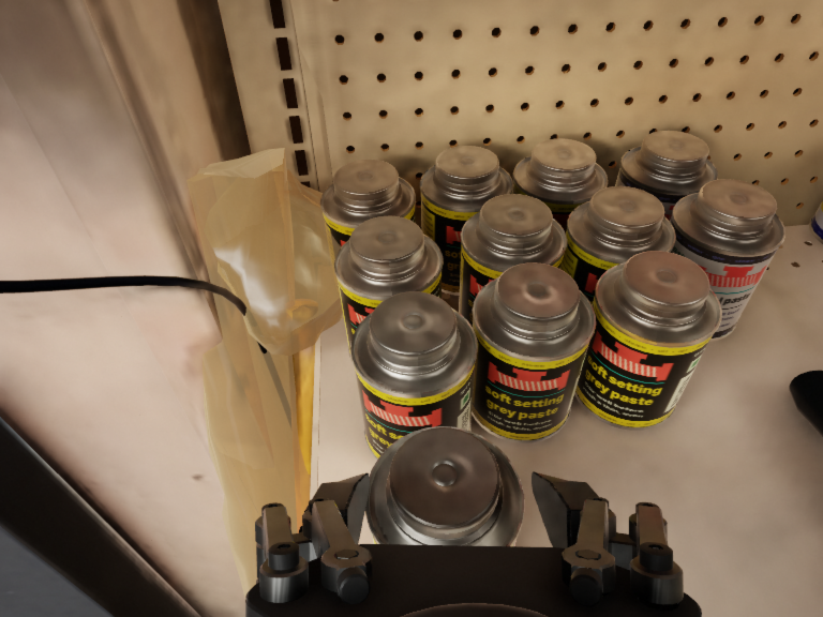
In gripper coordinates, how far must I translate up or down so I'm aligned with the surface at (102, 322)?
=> 6 cm up
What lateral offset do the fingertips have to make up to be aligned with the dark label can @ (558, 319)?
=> 6 cm to the right
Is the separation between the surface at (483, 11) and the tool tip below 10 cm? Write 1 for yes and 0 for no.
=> 0
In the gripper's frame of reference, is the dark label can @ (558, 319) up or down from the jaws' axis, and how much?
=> 6 cm up
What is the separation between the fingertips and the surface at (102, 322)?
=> 28 cm
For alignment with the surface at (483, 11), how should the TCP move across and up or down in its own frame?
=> 3 cm to the right, 26 cm up
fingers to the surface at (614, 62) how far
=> 31 cm
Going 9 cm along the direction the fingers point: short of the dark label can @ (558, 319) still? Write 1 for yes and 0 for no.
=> 0
